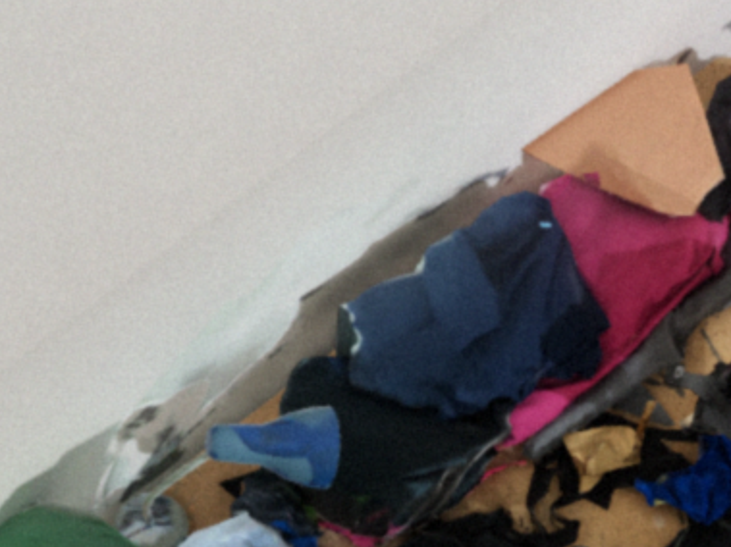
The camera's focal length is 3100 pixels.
Quick one: is the navy blue fabric at pixel (492, 282) under 1 ft wide?
yes
In the real world, how long is the navy blue fabric at pixel (492, 282)? Tell me briefly.
About 1.3 ft.
Find the depth of the black fabric offcut at pixel (656, 455). Answer in a sentence.
It's roughly 15.0 ft from the lens.
Looking at this photo, what's the depth of the navy blue fabric at pixel (492, 282)? Tell me briefly.
14.7 ft from the camera.
